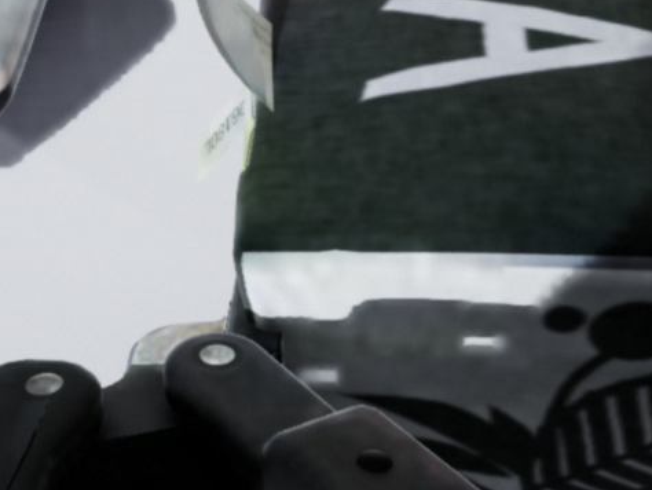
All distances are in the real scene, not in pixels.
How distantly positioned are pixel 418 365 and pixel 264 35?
51mm

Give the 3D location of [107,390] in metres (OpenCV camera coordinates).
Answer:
(-0.025, 0.017, 0.121)

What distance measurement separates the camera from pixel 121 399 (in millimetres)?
119

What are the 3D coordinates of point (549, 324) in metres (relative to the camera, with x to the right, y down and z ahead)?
(0.027, 0.009, 0.126)

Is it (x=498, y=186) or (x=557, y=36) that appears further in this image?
(x=557, y=36)

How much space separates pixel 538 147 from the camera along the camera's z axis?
12.8 cm

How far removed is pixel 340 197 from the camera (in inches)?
4.89

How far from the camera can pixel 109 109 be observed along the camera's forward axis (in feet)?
0.93

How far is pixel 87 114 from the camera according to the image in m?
0.28

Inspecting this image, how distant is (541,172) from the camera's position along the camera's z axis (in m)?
0.13

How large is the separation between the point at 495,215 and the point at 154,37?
0.547 feet

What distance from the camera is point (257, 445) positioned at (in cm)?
10.3

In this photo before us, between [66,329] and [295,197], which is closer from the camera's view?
[295,197]

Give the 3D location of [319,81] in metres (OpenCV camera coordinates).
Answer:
(-0.001, -0.022, 0.140)

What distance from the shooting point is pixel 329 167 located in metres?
0.13

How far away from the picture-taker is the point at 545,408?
0.14m

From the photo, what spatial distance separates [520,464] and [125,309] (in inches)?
8.50

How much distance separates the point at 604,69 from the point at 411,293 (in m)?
0.04

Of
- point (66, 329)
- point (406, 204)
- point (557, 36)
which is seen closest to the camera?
point (406, 204)

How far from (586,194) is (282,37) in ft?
0.17

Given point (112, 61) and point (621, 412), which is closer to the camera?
point (621, 412)

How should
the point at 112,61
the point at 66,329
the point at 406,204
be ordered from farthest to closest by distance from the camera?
the point at 66,329, the point at 112,61, the point at 406,204
